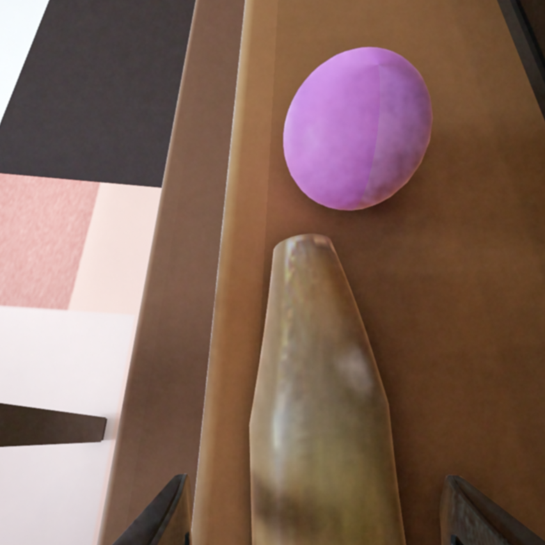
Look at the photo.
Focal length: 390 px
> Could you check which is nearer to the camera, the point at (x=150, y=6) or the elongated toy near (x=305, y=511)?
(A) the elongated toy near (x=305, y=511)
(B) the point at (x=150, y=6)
A
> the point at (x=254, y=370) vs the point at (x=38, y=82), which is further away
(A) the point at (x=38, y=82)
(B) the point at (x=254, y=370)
A
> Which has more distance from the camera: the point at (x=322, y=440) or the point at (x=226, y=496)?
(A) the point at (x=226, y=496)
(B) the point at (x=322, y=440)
A
